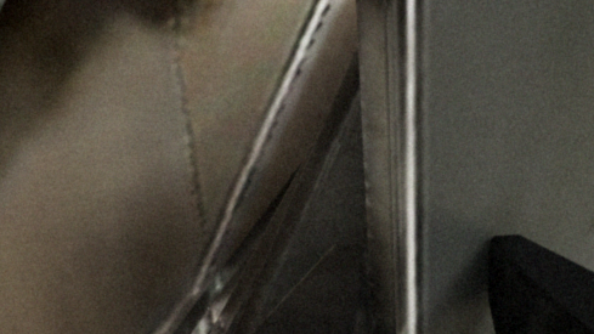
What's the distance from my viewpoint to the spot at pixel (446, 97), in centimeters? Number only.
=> 8.6
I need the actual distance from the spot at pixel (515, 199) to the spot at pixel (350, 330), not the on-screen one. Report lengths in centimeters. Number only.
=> 4.4
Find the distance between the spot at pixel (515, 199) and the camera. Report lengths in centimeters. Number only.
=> 10.9
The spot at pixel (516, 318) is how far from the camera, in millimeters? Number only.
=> 91
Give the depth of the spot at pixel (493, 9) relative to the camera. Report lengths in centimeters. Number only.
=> 8.9
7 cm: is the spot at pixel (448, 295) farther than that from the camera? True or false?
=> true
